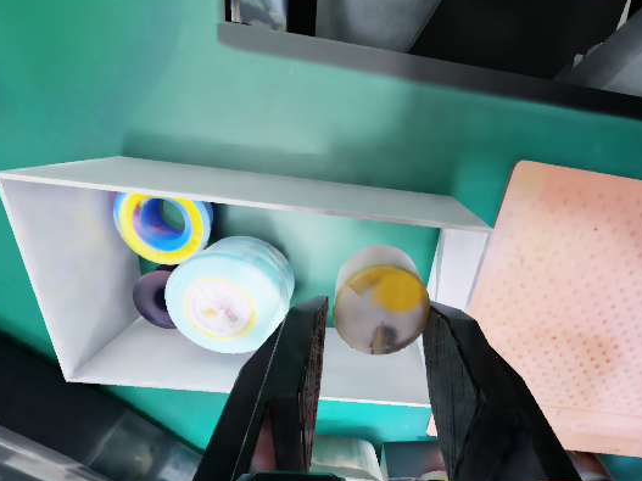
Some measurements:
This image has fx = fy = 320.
Say whether the white open box near (74, 242) is left of the gripper.
Yep.

How far laterally do the gripper fingers have to travel to be aligned with the light blue cylinder near (204, 289) in centimetres? Tell me briefly.
Something like 7.3 centimetres left.

Tell me the distance from the viewpoint to the light blue cylinder near (204, 289). Answer in centimetres. Tell me briefly.
13.5 centimetres.

What is the projected distance from the fingertips to the white open box near (74, 242) along the approach direction in centimetres? Tell me briefly.
About 3.1 centimetres.

